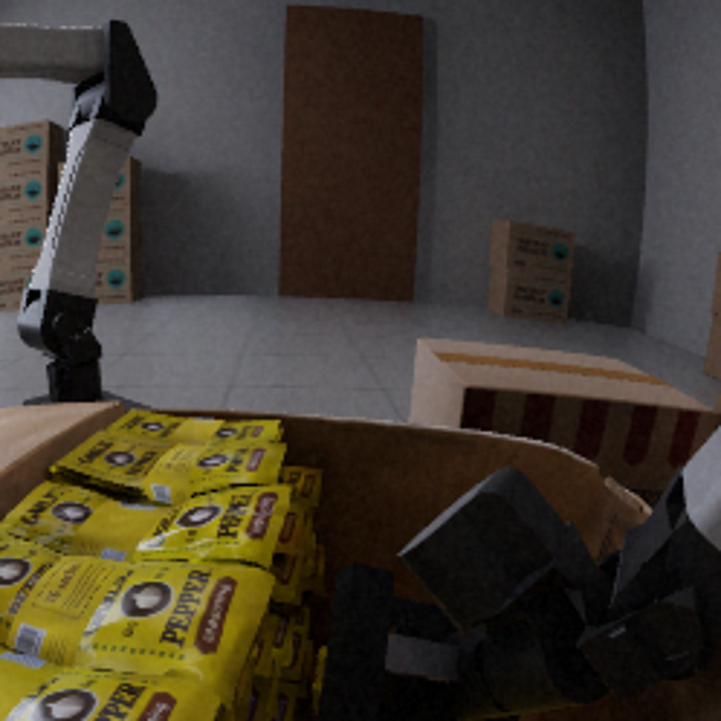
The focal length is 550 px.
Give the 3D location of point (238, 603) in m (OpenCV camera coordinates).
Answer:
(-0.048, 0.096, 0.196)

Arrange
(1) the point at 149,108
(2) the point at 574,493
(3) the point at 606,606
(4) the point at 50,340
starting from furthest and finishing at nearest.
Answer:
(1) the point at 149,108 → (4) the point at 50,340 → (2) the point at 574,493 → (3) the point at 606,606

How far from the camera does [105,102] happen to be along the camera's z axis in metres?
0.498

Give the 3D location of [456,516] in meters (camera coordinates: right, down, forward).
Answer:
(0.043, 0.067, 0.232)

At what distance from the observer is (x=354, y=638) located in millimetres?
251

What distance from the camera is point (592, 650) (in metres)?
0.186

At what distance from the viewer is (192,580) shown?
0.669 feet

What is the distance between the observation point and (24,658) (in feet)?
0.525

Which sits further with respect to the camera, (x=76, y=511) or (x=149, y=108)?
(x=149, y=108)

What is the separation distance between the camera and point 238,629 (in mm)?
185

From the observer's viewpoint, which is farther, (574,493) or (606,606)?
(574,493)

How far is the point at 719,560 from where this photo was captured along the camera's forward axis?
165 millimetres

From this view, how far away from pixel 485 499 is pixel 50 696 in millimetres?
189

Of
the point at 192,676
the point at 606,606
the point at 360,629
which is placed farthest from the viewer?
the point at 360,629

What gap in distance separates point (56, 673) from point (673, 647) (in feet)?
0.790

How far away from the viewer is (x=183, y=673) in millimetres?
159

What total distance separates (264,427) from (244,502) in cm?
15.9

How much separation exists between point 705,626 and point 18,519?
1.104ft

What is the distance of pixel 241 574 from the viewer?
0.214 meters

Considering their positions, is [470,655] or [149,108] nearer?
[470,655]

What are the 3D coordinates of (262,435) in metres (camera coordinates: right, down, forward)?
(-0.074, 0.056, 0.405)

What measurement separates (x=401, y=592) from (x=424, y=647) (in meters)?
0.218

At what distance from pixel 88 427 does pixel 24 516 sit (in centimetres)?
13.0
